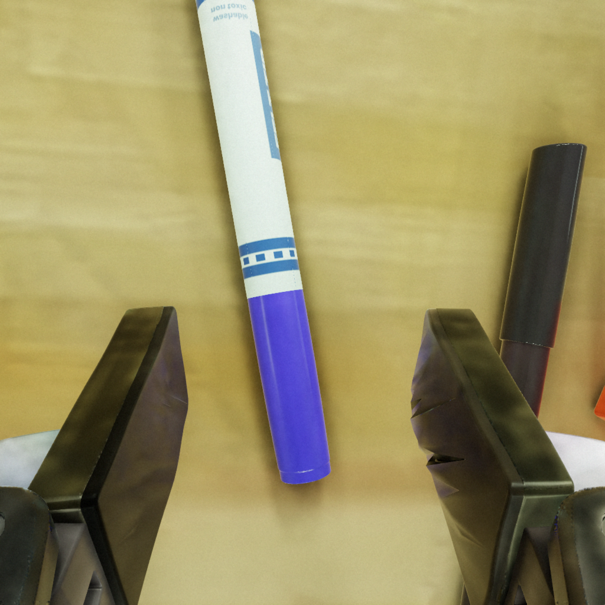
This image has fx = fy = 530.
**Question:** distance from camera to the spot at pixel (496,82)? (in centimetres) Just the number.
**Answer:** 15.2

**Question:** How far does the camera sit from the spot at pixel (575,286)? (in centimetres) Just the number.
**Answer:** 15.4

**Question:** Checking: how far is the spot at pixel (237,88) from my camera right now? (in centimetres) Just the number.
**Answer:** 12.5

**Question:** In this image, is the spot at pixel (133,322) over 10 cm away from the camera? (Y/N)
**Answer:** N

